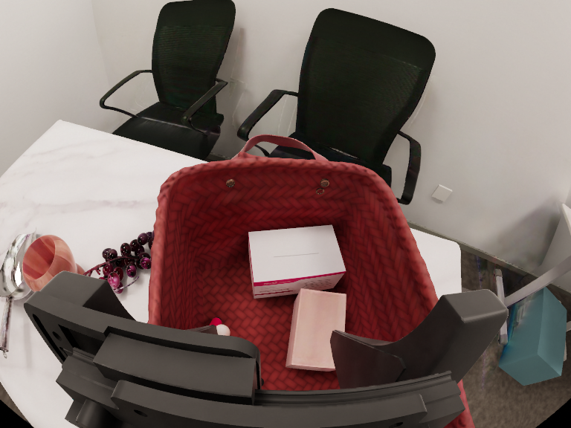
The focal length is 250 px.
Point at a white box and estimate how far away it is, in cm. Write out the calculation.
Location: (287, 265)
Opposite edges: (249, 265), (341, 255)
Span in pixels = sqrt((341 - 249)^2 + (265 - 255)^2) = 93 px
Real span: about 12.4 cm
Distance = focal length * real span / span in pixels = 250 * 12.4 / 93 = 33.3 cm
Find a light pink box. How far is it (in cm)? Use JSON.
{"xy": [302, 350], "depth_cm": 26.3}
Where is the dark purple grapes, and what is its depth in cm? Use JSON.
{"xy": [116, 280], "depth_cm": 30.9}
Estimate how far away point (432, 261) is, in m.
0.427
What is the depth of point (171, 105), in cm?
112.1
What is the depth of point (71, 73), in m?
1.005
